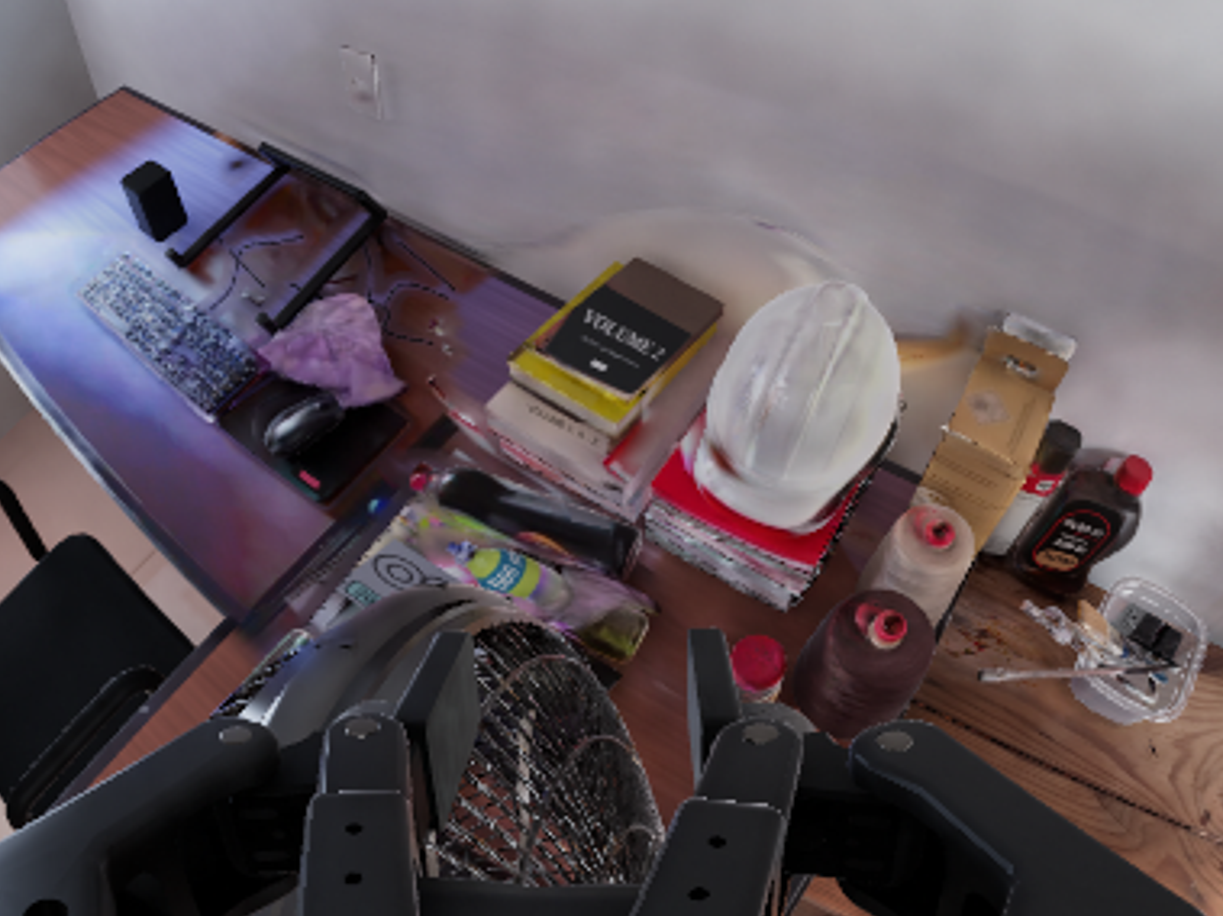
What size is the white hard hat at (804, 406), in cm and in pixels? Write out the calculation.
Actual size ≈ 27.5 cm
Edge pixels: (745, 526), (863, 290)
Size in pixels = √((863 − 745)² + (526 − 290)²) = 264 px
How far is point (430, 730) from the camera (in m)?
0.116
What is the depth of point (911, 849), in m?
0.097
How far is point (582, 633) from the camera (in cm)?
86.6
